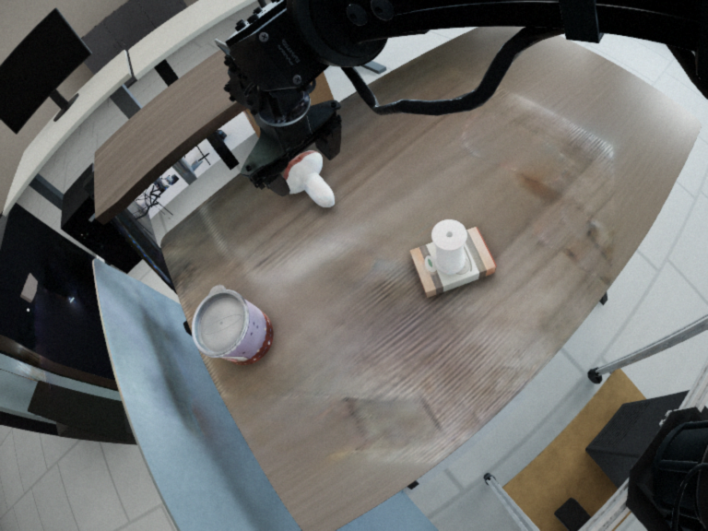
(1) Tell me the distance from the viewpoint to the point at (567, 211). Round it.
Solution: 32 centimetres
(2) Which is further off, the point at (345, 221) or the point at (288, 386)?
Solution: the point at (345, 221)
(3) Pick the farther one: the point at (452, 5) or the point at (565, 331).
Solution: the point at (565, 331)
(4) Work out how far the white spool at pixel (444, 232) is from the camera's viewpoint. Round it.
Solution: 27 centimetres
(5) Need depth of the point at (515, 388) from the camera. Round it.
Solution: 26 centimetres
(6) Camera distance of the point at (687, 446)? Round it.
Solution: 15 centimetres
